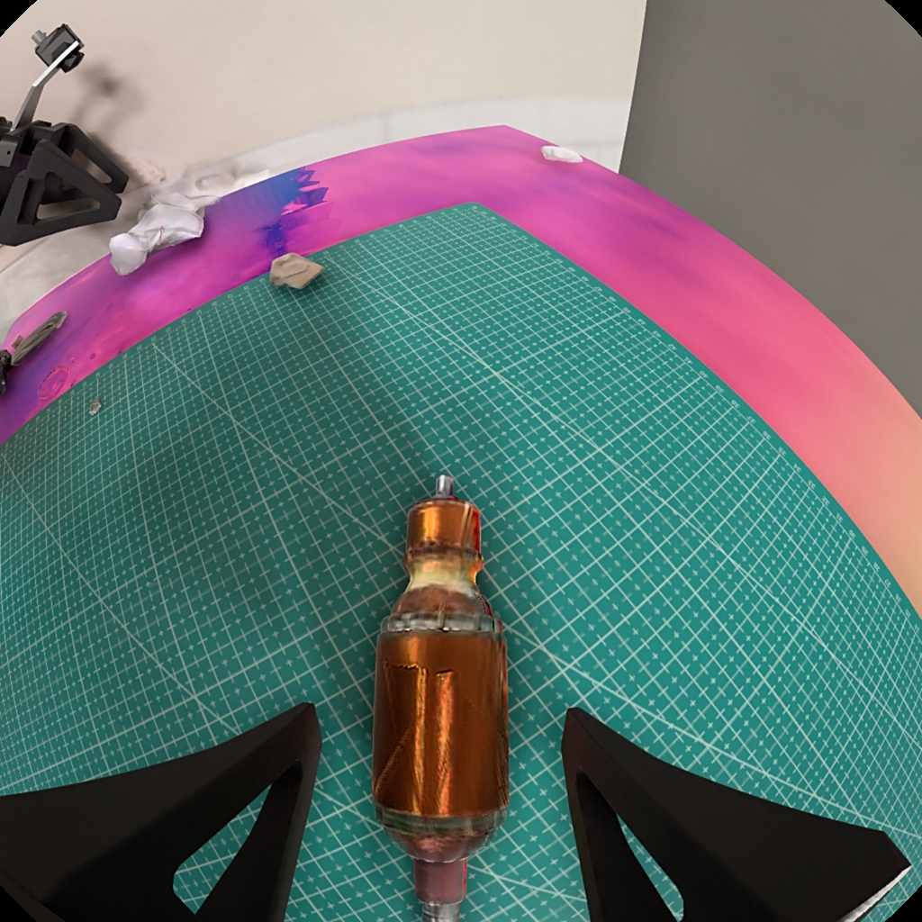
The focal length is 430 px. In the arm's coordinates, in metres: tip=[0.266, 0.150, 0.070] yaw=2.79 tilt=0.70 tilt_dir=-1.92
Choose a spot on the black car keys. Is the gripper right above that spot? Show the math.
Black car keys: at (25, 349)
Spot straight below the gripper: (440, 729)
Offset right in the image ≈ -0.329 m
Offset up in the image ≈ 0.188 m
Image right, in the arm's axes = (cos(yaw), sin(yaw)) = (cos(2.79), sin(2.79)) = (-0.939, 0.344)
Image up, in the arm's axes = (-sin(yaw), cos(yaw)) = (-0.344, -0.939)
Move = offset right * image right + offset up * image up = -0.329 * (-0.939, 0.344) + 0.188 * (-0.344, -0.939) = (0.244, -0.290) m
Goal = tip + move = (0.266, 0.150) + (0.244, -0.290) = (0.510, -0.140) m
Distance to move = sqrt(0.244^2 + (-0.290)^2) = 0.379 m
Lined up (within 0.02 m)? 0.379 >= 0.02, so no
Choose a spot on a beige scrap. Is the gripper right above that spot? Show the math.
Beige scrap: at (287, 274)
Spot straight below the gripper: (440, 729)
Offset right in the image ≈ -0.084 m
Offset up in the image ≈ 0.193 m
Image right, in the arm's axes = (cos(yaw), sin(yaw)) = (cos(2.79), sin(2.79)) = (-0.939, 0.344)
Image up, in the arm's axes = (-sin(yaw), cos(yaw)) = (-0.344, -0.939)
Move = offset right * image right + offset up * image up = -0.084 * (-0.939, 0.344) + 0.193 * (-0.344, -0.939) = (0.012, -0.210) m
Goal = tip + move = (0.266, 0.150) + (0.012, -0.210) = (0.278, -0.060) m
Distance to move = sqrt(0.012^2 + (-0.210)^2) = 0.210 m
Lined up (within 0.02 m)? 0.210 >= 0.02, so no
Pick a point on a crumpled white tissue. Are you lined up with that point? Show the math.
Crumpled white tissue: at (186, 216)
Spot straight below the gripper: (440, 729)
Offset right in the image ≈ -0.208 m
Offset up in the image ≈ 0.303 m
Image right, in the arm's axes = (cos(yaw), sin(yaw)) = (cos(2.79), sin(2.79)) = (-0.939, 0.344)
Image up, in the arm's axes = (-sin(yaw), cos(yaw)) = (-0.344, -0.939)
Move = offset right * image right + offset up * image up = -0.208 * (-0.939, 0.344) + 0.303 * (-0.344, -0.939) = (0.091, -0.356) m
Goal = tip + move = (0.266, 0.150) + (0.091, -0.356) = (0.357, -0.206) m
Distance to move = sqrt(0.091^2 + (-0.356)^2) = 0.367 m
Lined up (within 0.02 m)? 0.367 >= 0.02, so no
